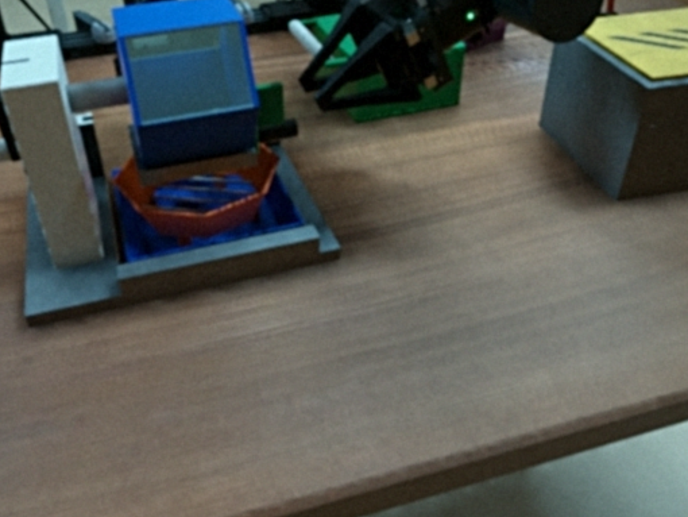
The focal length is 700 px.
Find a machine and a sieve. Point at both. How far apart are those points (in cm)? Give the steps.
Machine: at (76, 246), depth: about 56.8 cm
Sieve: at (188, 228), depth: about 58.0 cm
Gap in the image plane: about 9.0 cm
Depth gap = 58.0 - 56.8 = 1.2 cm
Straight-line distance = sqrt(gap in the image plane^2 + depth gap^2) = sqrt(9.0^2 + 1.2^2) = 9.1 cm
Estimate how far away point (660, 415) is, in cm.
46.5
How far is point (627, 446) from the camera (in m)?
1.298
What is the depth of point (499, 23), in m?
0.951
